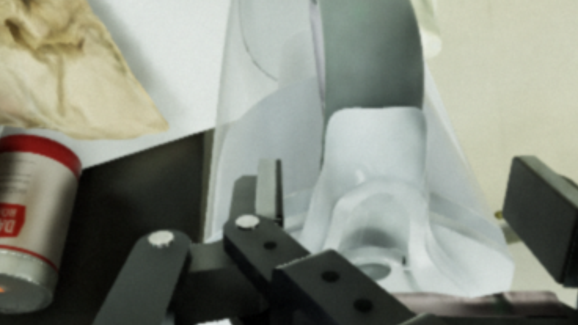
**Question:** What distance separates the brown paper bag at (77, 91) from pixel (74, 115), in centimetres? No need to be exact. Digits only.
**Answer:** 2

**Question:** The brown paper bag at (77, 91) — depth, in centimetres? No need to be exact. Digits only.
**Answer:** 37

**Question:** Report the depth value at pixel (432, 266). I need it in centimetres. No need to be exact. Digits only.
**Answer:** 19

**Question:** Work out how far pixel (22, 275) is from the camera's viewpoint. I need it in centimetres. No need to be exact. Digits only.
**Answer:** 43

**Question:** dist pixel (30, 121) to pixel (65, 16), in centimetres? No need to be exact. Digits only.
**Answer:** 10

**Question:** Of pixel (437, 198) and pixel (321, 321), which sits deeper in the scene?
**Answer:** pixel (437, 198)

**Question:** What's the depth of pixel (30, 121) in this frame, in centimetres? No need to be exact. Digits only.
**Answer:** 40

